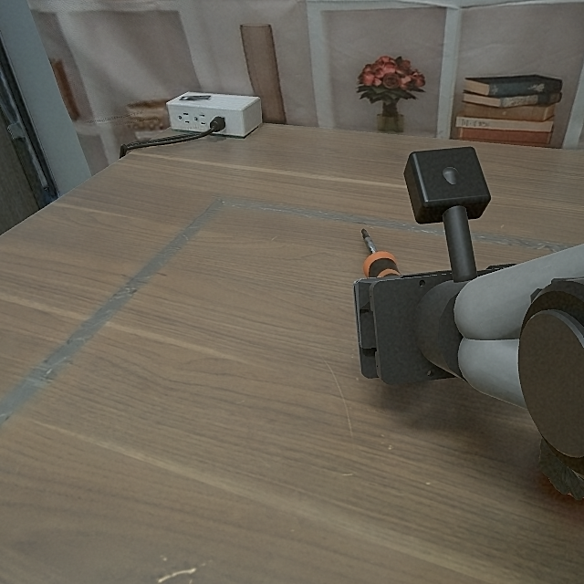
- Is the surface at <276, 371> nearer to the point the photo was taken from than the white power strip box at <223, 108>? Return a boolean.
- True
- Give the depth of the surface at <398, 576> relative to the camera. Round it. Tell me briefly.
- Estimated at 28 centimeters.
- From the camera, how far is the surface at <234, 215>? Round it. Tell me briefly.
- 61 centimeters or so.
